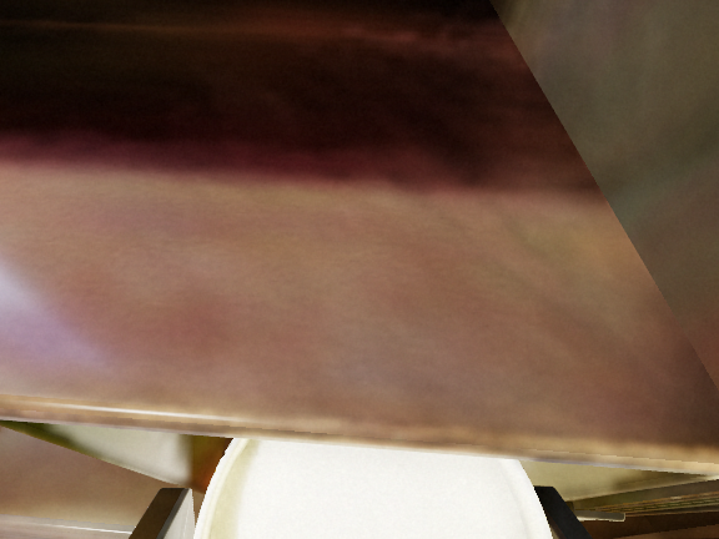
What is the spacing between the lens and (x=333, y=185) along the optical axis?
84mm

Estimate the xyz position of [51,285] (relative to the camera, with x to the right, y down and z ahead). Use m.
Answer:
(-0.056, 0.003, 0.062)

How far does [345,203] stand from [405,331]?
0.033 m

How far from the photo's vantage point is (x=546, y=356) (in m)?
0.061

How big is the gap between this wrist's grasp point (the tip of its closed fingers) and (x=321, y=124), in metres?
0.100

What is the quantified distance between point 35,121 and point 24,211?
3.8 centimetres

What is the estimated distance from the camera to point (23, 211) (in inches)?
2.82

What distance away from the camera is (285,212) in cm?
7.7

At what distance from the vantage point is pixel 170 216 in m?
0.074

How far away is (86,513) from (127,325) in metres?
0.148

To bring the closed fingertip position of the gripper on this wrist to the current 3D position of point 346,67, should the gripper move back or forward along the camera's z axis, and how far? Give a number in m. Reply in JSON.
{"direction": "forward", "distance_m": 0.025}

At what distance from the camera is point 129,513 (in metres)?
0.145

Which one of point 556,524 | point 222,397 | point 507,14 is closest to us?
point 222,397

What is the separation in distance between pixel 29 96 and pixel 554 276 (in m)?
0.147

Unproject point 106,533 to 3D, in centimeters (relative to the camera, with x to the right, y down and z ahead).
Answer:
(-10.5, 10.9, 14.0)

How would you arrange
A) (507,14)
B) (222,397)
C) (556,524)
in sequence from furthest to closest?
1. (507,14)
2. (556,524)
3. (222,397)

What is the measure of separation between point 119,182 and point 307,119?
0.051 m

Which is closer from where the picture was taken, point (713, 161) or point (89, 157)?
point (713, 161)

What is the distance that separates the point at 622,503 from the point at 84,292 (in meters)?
0.140

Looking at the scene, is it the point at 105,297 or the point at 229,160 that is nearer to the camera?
the point at 105,297

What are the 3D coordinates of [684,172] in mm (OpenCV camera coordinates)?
(58, -17, 68)

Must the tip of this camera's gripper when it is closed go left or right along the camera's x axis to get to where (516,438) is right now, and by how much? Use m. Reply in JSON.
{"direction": "right", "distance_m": 0.024}

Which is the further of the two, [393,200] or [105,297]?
[393,200]

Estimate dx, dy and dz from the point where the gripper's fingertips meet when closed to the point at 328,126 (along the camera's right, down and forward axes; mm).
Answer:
(-7, -99, 3)

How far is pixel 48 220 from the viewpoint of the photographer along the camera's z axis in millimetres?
71

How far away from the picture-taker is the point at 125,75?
110mm

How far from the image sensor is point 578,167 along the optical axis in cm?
9.4
